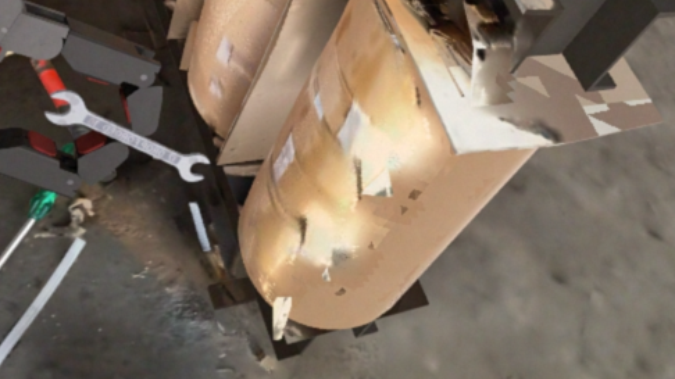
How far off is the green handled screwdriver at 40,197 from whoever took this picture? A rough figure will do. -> 1.08 m
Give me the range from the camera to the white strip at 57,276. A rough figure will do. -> 1.06 m
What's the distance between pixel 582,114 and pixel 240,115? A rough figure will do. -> 0.46 m
